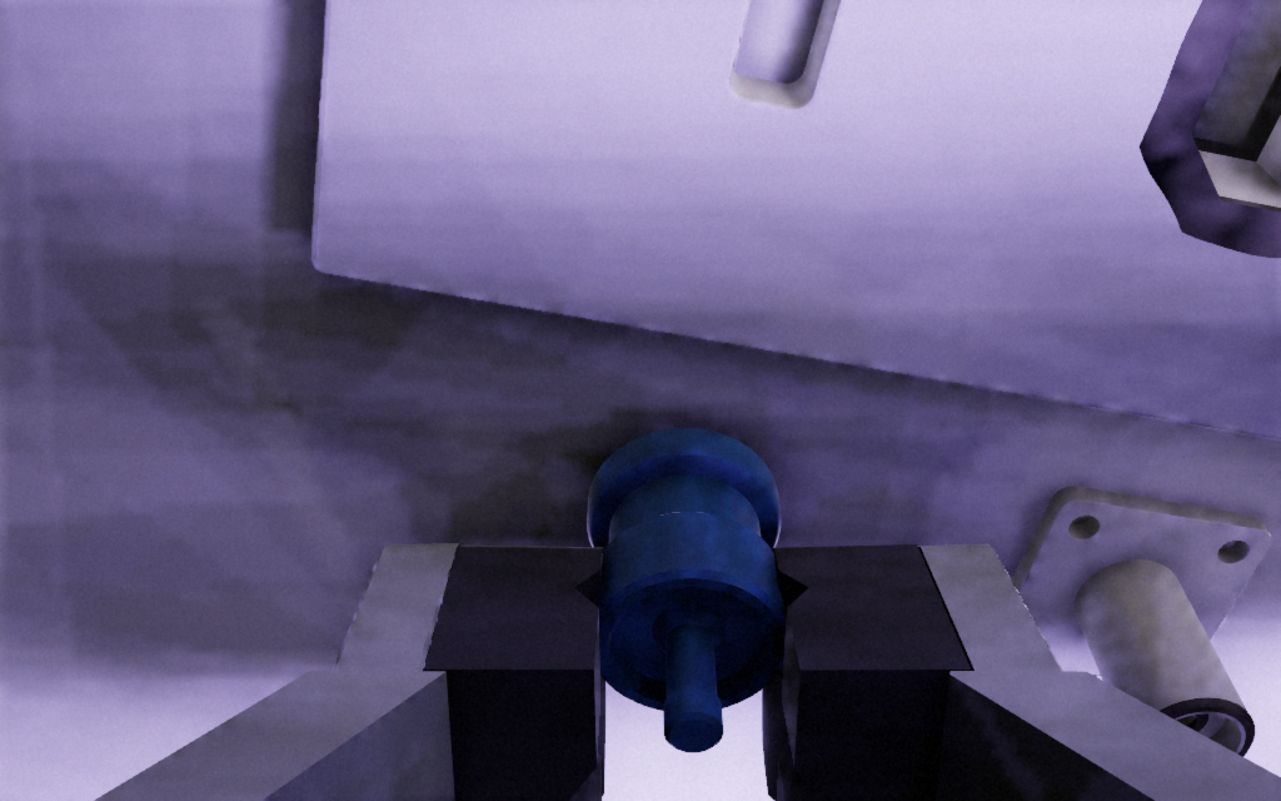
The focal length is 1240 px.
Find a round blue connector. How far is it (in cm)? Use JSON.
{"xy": [669, 488], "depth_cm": 8.3}
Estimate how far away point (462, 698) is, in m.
0.069
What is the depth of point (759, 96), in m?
0.071
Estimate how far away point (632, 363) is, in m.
0.090
